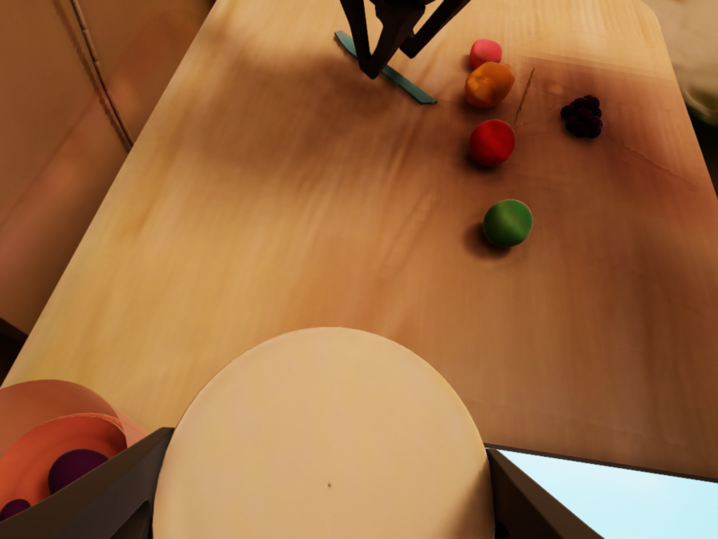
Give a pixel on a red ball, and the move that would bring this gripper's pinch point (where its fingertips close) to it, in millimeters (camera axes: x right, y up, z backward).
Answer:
(500, 145), offset (97, 123, -182)

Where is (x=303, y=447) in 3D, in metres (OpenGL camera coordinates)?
(-0.012, -0.038, -0.096)

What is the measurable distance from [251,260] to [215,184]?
61 millimetres

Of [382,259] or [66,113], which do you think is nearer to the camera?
[382,259]

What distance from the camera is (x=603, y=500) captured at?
0.199 m

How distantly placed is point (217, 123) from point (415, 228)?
15.6cm

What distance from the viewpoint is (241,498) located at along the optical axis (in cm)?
9.0

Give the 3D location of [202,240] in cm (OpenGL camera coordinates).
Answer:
(-9.2, 1.7, -26.0)

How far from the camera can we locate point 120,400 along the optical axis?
212 mm

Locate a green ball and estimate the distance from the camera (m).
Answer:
(506,222), 0.253 m

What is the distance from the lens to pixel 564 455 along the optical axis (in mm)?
208

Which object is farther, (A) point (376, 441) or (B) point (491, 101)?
(B) point (491, 101)

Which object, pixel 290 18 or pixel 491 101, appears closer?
pixel 491 101

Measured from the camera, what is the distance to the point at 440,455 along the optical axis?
9.7 cm

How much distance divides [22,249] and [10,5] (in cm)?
24.1

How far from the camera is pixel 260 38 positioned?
0.357 m

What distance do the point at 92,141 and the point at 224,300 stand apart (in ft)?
1.392

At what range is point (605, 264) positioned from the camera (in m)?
0.275

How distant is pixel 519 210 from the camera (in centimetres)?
25.3
